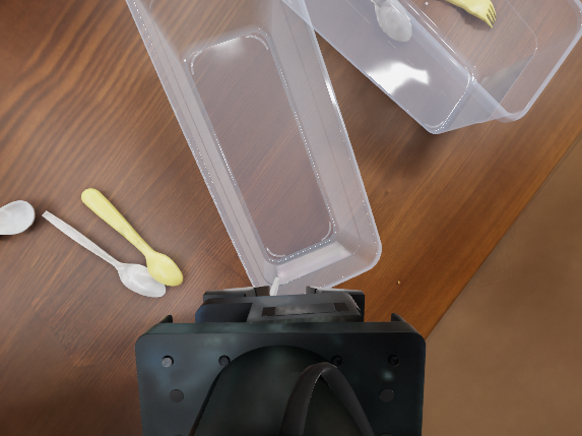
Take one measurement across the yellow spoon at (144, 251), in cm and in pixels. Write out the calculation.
Actual size ≈ 15.9 cm
Opposite edges: (84, 191), (178, 285)
Size in the image = sqrt((178 - 84)^2 + (285 - 191)^2) = 133 px
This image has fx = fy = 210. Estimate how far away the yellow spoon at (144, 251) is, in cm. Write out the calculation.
Distance = focal length * actual size / size in the image = 210 * 15.9 / 133 = 25.1 cm
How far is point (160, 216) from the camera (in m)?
0.272
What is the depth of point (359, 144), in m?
0.294
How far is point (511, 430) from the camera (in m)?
0.219
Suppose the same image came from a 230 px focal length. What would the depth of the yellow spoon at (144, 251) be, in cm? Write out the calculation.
Distance = focal length * actual size / size in the image = 230 * 15.9 / 133 = 27.5 cm
